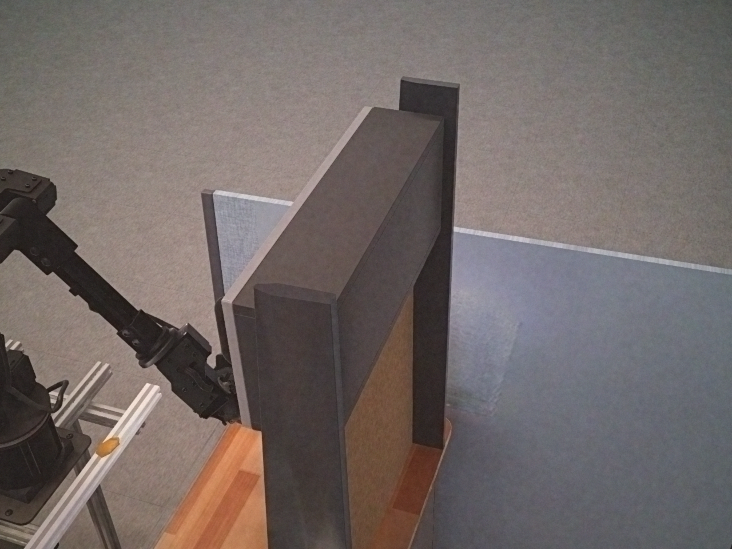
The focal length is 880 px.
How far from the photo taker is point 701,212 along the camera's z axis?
2480mm

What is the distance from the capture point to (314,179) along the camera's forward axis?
2.540ft

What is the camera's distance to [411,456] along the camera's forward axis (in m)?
1.151

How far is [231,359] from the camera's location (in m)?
0.684

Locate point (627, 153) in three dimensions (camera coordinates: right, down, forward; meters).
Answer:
(0.811, -0.376, 2.741)

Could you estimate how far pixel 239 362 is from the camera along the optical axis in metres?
0.683

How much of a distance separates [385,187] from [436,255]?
0.219m

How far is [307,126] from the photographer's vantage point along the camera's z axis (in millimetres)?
2932

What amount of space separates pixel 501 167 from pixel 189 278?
3.327ft

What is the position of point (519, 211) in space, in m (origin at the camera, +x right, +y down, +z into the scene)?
(0.437, -0.180, 2.509)

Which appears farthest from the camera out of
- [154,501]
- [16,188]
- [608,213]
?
[608,213]

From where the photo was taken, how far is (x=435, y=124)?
2.775 feet

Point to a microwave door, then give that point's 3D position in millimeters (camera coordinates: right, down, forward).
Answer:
(226,337), at (-115, 52, 723)

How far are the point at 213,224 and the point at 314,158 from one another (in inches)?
59.81

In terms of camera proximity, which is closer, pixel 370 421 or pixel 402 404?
pixel 370 421

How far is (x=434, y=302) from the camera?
100.6cm

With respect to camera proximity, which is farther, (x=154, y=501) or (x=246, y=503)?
(x=154, y=501)

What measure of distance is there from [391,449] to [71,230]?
1.720m
